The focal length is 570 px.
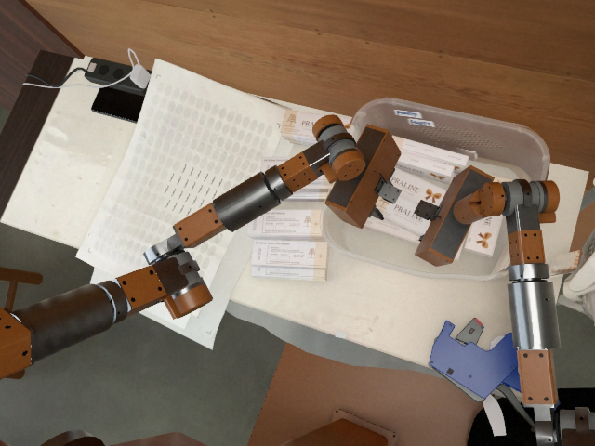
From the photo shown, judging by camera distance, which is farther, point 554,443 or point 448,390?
point 448,390

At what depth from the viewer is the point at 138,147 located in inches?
50.64

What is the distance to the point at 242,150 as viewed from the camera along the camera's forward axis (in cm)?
122.7

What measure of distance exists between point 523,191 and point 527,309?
0.507 ft

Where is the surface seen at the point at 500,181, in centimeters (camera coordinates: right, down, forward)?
(38.4, -7.8, 106.8)

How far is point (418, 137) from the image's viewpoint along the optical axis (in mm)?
1114

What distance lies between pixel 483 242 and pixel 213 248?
21.25 inches

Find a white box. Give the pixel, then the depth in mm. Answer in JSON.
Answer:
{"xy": [413, 163], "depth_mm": 1088}

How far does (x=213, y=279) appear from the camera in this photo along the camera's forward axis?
116.7cm

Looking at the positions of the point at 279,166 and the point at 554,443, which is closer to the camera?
the point at 554,443

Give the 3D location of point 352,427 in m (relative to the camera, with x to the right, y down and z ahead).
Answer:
(0.136, 0.503, 1.386)

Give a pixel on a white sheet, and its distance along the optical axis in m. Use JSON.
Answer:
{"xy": [239, 257], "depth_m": 1.174}

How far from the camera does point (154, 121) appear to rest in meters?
1.279

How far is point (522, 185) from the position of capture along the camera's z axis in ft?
2.471

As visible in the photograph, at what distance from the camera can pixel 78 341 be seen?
710 millimetres

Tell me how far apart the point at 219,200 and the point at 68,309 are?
0.851 ft

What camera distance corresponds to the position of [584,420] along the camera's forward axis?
679 millimetres

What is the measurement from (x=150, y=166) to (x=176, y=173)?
68 mm

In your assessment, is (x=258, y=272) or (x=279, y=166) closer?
(x=279, y=166)
